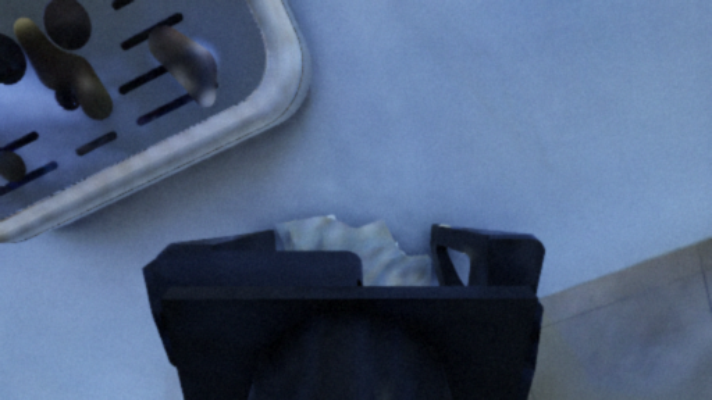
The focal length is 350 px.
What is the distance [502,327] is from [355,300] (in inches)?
1.66

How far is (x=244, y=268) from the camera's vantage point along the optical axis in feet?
0.375

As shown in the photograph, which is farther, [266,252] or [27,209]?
[27,209]

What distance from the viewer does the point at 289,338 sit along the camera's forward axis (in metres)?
0.094

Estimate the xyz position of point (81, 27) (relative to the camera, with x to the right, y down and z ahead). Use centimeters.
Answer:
(-13.0, -8.2, 16.6)

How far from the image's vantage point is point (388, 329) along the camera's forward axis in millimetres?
92

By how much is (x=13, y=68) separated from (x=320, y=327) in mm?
201

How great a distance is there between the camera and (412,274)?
196mm

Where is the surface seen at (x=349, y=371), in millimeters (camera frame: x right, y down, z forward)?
(-1, 38, 77)

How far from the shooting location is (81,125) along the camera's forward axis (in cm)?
14.9

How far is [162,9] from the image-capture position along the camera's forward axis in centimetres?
13.7

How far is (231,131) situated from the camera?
0.150m

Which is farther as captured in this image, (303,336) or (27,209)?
(27,209)

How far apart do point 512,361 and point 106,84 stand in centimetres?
18.1

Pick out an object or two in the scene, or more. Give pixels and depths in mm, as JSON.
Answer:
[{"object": "drip tray", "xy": [202, 54], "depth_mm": 140}, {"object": "coffee machine", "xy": [217, 134], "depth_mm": 150}]

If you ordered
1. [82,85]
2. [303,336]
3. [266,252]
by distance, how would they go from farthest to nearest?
1. [82,85]
2. [266,252]
3. [303,336]

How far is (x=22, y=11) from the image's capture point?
13.9 cm

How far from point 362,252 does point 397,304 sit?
0.082 metres
